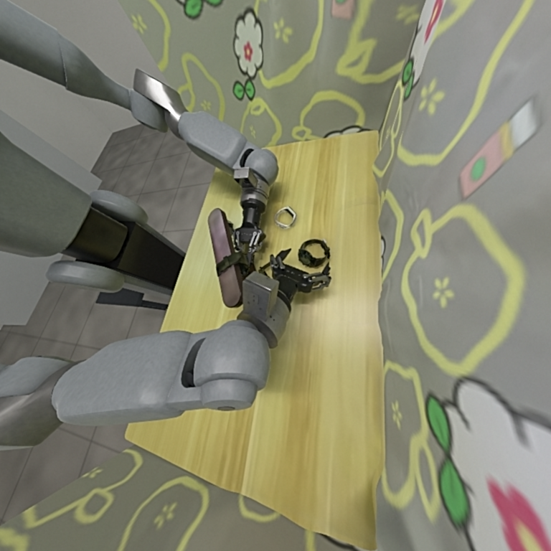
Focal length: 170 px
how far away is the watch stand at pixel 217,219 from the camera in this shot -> roughly 386 millimetres
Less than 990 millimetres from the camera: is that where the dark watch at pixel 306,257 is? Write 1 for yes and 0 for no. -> 1
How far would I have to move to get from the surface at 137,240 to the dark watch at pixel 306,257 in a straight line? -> roughly 517 millimetres
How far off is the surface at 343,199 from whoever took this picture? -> roughly 491 millimetres
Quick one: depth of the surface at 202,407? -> roughly 192 millimetres
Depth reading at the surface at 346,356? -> roughly 363 millimetres
